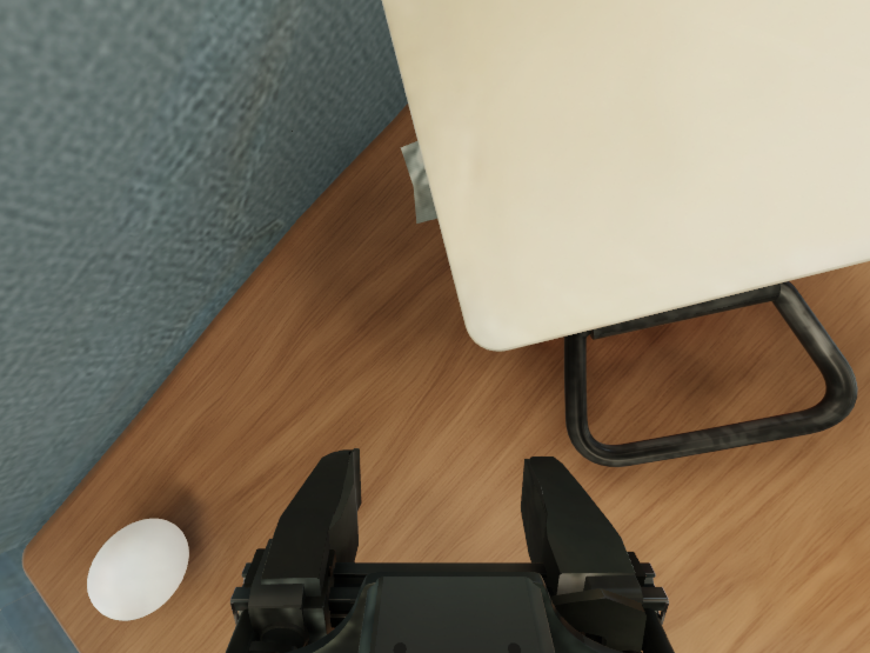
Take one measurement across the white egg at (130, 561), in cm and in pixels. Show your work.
Physical span ≈ 4.1 cm
Edge pixels: (109, 540), (167, 598)
Span in pixels = sqrt((167 - 109)^2 + (598 - 540)^2) = 82 px
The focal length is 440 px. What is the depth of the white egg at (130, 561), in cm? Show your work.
Depth = focal length * physical span / span in pixels = 440 * 4.1 / 82 = 22.0 cm
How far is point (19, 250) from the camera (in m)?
0.153
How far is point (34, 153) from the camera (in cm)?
13.6
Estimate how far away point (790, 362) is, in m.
0.194
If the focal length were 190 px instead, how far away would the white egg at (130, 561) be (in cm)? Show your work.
Depth = focal length * physical span / span in pixels = 190 * 4.1 / 82 = 9.5 cm
